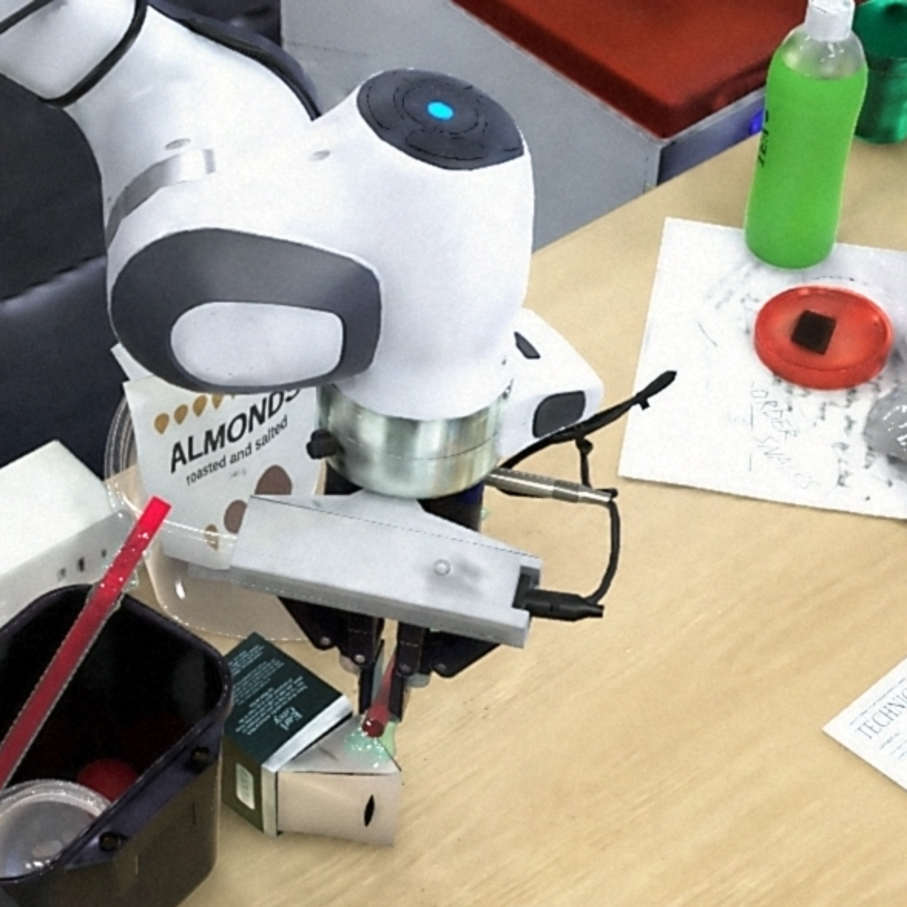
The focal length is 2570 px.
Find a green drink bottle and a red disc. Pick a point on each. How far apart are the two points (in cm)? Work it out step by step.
Green drink bottle: at (801, 94), depth ≈ 172.9 cm
Red disc: at (853, 349), depth ≈ 176.8 cm
Difference across the image ≈ 17.2 cm
Depth difference = 176.8 - 172.9 = 3.9 cm
Total distance = sqrt(difference across the image^2 + depth difference^2) = sqrt(17.2^2 + 3.9^2) = 17.6 cm
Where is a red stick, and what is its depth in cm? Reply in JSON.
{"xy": [367, 741], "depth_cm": 125.7}
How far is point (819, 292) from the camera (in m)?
1.81
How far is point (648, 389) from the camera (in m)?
1.20
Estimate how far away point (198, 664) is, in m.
1.37
